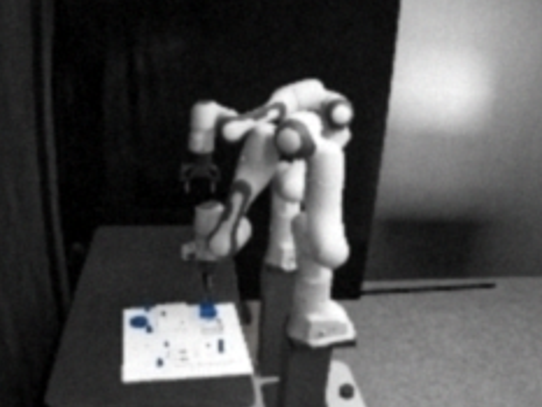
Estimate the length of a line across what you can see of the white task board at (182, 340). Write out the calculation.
Actual size ≈ 37.5 cm
Endpoints: (123, 345), (241, 337)
Size in the image = √((241 − 123)² + (345 − 337)²) = 118 px
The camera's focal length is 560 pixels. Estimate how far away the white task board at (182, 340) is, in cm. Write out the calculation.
Depth = focal length × actual size ÷ size in the image = 560 × 37.5 ÷ 118 = 178.0 cm
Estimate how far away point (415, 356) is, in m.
3.048
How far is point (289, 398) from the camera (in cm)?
186.4
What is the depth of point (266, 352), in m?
2.378
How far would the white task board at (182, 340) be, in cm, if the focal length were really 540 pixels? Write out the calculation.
Depth = focal length × actual size ÷ size in the image = 540 × 37.5 ÷ 118 = 171.6 cm
